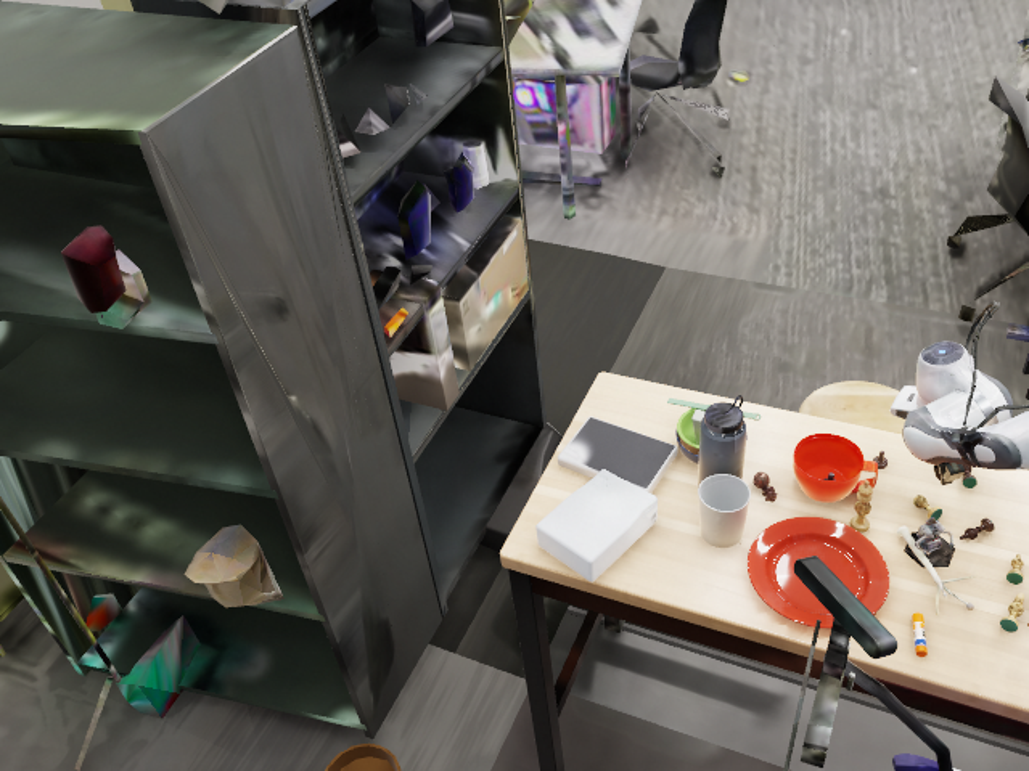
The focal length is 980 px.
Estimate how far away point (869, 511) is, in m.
1.88
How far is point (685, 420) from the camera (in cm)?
212.8
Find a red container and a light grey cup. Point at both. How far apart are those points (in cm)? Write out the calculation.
Red container: pixel (825, 456), depth ≈ 204.6 cm
Light grey cup: pixel (721, 506), depth ≈ 196.1 cm
Offset across the image ≈ 25.5 cm
Depth offset = 204.6 - 196.1 = 8.5 cm
Distance = √(offset across the image² + depth offset²) = √(25.5² + 8.5²) = 26.9 cm
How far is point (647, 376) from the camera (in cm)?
381.0
